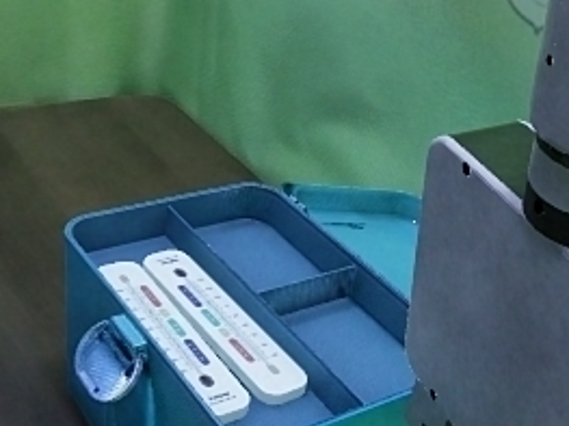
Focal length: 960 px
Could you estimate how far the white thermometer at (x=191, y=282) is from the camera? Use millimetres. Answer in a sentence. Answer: The white thermometer at (x=191, y=282) sits about 587 mm away.
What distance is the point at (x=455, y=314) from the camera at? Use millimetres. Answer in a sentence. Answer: Its depth is about 401 mm.
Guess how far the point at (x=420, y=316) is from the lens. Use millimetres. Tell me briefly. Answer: Somewhere near 431 mm.
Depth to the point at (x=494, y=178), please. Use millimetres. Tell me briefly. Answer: Roughly 356 mm from the viewpoint.
